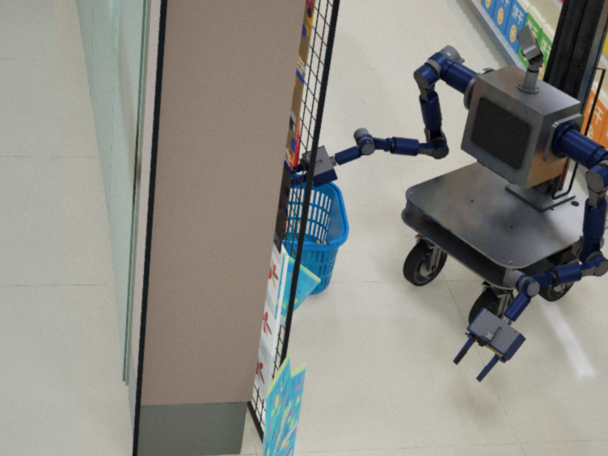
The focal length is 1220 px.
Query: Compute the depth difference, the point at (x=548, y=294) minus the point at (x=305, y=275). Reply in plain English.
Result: By about 1.07 metres.
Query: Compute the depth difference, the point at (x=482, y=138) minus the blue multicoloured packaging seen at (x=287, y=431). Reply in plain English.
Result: By about 0.63 metres.
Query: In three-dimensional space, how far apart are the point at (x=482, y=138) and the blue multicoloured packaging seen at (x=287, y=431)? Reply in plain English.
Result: 1.20 metres or so.
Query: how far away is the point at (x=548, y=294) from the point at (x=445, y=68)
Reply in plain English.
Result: Just about 0.87 metres.
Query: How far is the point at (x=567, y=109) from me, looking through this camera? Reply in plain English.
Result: Depth: 3.74 metres.
